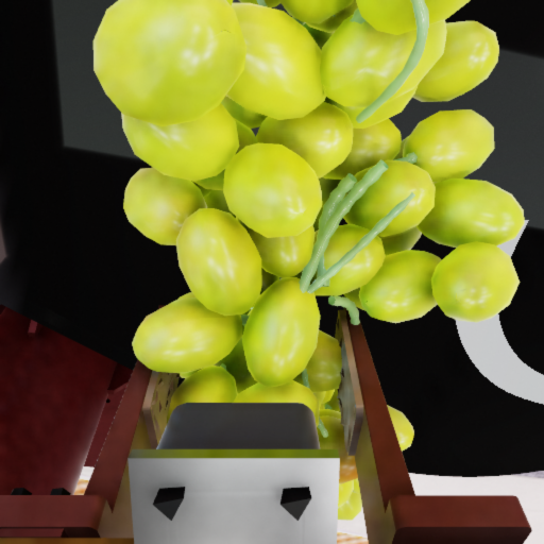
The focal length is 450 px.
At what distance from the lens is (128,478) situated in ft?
0.345

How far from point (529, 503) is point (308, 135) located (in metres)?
1.476

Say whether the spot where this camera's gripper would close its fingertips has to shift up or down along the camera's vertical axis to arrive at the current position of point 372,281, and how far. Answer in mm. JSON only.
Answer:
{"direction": "up", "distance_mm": 18}

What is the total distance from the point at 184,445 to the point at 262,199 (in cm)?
5.2

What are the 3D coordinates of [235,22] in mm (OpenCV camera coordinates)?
(-5, -35, 64)

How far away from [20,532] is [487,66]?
0.501 feet

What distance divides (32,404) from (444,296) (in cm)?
35.6

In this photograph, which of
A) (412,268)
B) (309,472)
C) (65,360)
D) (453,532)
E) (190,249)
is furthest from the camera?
(65,360)

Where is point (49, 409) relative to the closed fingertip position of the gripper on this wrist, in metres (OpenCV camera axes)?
(-0.176, 0.091, 0.215)

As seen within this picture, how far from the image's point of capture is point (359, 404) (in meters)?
0.117

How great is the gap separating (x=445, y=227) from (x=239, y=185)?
0.210ft

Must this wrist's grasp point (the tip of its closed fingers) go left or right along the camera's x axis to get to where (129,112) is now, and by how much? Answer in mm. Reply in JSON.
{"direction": "left", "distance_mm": 19}

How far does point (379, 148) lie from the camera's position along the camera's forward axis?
0.421 feet

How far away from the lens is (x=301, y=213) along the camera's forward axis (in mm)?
95

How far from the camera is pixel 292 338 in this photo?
11.8 cm

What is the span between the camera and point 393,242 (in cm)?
14.6

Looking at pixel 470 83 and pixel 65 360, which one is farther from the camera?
pixel 65 360

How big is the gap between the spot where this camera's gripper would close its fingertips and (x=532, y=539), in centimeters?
164.1

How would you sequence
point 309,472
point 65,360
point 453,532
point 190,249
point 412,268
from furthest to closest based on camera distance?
point 65,360 → point 412,268 → point 190,249 → point 453,532 → point 309,472

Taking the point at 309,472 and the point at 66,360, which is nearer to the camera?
the point at 309,472

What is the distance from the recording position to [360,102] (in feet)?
0.324

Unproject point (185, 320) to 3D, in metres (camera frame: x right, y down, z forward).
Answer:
(-0.023, 0.013, 0.119)

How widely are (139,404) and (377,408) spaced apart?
6.1cm

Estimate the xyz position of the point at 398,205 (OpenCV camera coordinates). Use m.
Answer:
(0.033, -0.017, 0.117)

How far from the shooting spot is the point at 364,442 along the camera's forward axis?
11.5cm

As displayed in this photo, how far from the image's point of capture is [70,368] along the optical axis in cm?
40.6

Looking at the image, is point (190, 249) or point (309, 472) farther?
point (190, 249)
